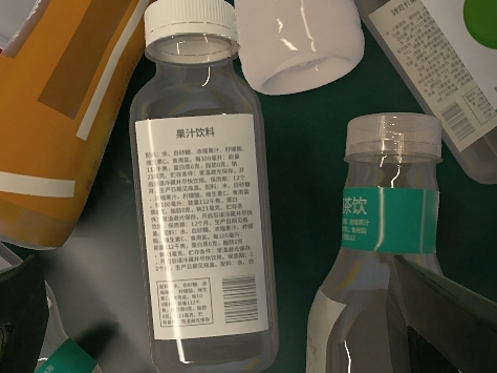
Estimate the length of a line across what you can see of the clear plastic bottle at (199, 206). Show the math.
Real size ≈ 5.2 cm
Edges: (137, 212), (269, 200)
Apparent size = √((269 − 137)² + (212 − 200)²) = 133 px
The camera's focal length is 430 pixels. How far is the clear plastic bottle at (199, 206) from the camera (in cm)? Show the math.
Distance from the camera = focal length × real size / apparent size = 430 × 5.2 / 133 = 16.8 cm
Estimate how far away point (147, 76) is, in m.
0.219
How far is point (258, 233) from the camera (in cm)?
16.9
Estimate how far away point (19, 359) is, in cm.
8.5
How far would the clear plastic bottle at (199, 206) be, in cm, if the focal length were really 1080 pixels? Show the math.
Distance from the camera = focal length × real size / apparent size = 1080 × 5.2 / 133 = 42.2 cm
